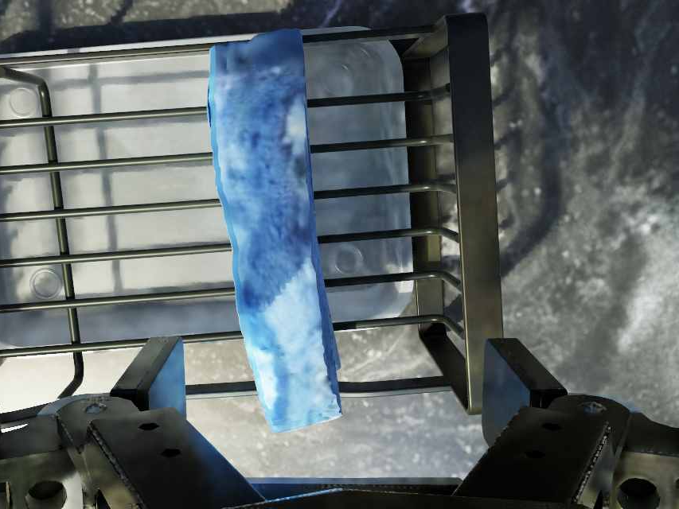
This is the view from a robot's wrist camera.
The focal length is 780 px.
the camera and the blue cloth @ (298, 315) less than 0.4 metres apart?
yes

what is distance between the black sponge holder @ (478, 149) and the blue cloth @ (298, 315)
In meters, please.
0.064 metres

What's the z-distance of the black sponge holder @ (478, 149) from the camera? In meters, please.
0.206 metres

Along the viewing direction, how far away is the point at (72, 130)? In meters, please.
0.284 metres

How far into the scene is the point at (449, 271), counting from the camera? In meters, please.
0.304 metres

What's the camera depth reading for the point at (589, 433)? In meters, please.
0.094 metres

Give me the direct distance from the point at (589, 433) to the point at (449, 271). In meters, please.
0.211 metres

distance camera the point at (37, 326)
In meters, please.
0.288 metres

